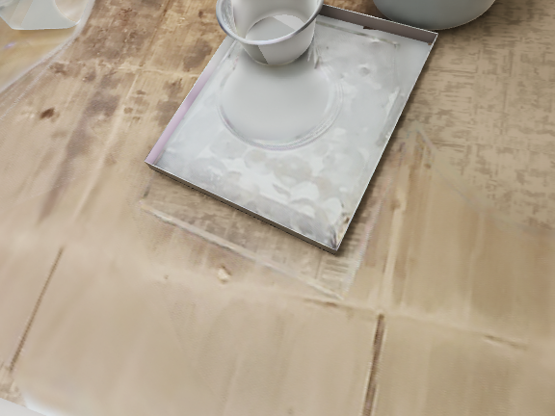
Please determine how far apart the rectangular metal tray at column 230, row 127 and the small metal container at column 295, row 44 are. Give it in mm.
About 147 mm.
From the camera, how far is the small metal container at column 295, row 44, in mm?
About 590 mm.
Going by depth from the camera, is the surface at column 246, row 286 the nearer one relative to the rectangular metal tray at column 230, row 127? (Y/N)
Y.
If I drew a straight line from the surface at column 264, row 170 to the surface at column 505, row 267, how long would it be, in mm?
About 309 mm.
